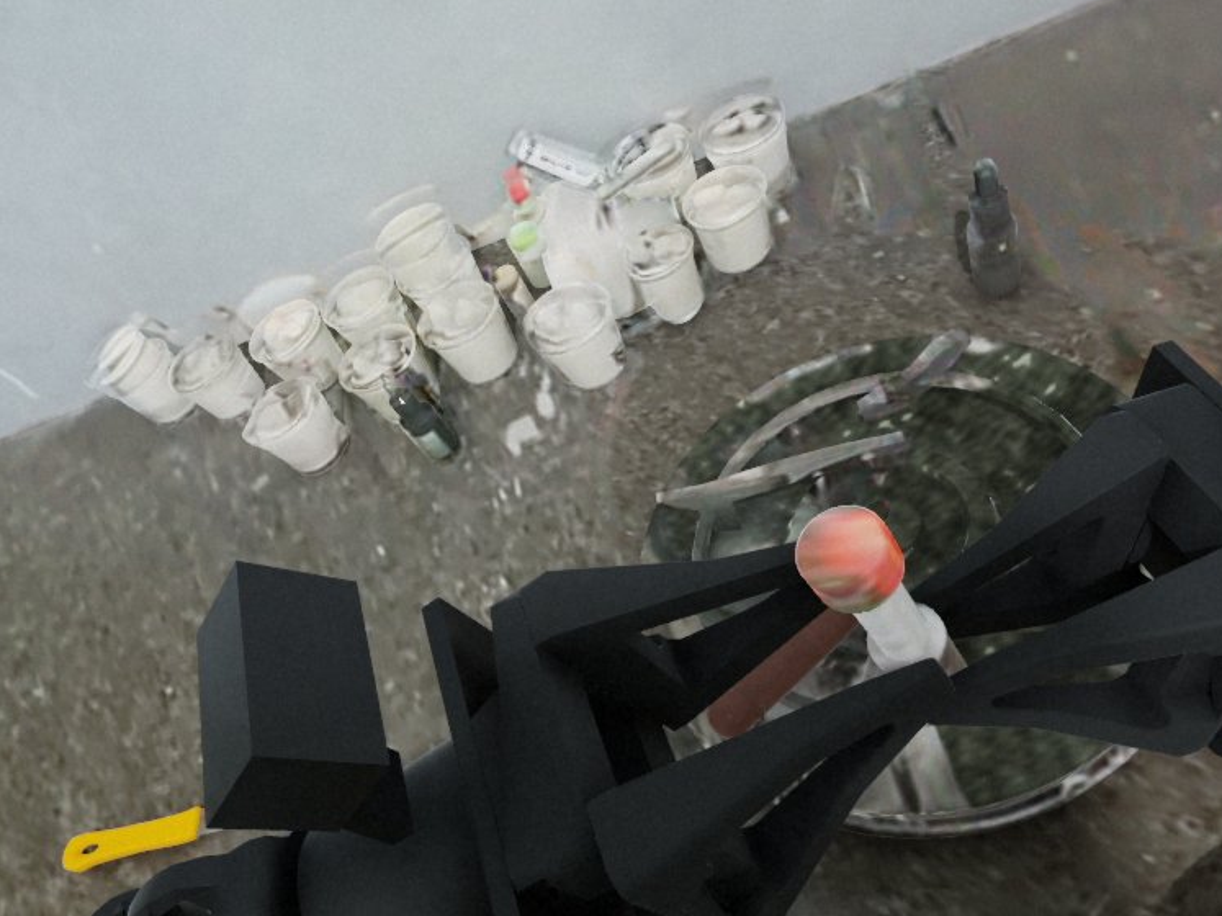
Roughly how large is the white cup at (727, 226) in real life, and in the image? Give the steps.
Real size ≈ 6.7 cm
Edges: (722, 167), (731, 273)
Size in pixels = √((731 - 722)² + (273 - 167)²) = 106 px
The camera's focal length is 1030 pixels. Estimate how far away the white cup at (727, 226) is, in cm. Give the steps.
Distance = focal length × real size / size in pixels = 1030 × 6.7 / 106 = 65.1 cm
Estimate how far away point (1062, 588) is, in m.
0.289
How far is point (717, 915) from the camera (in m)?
0.226
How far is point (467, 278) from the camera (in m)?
0.722
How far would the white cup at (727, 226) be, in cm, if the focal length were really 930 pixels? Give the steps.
Distance = focal length × real size / size in pixels = 930 × 6.7 / 106 = 58.8 cm
